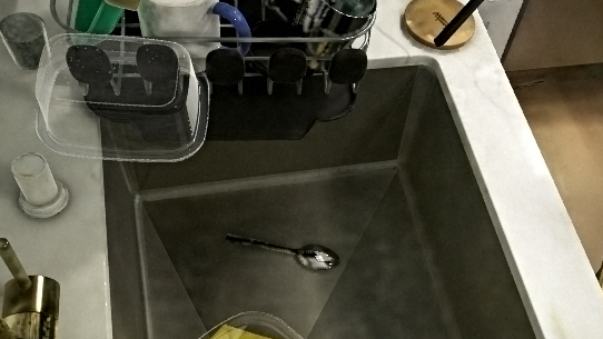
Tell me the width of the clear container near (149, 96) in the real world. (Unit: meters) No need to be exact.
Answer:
about 0.16 m
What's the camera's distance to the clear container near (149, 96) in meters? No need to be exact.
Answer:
about 0.63 m
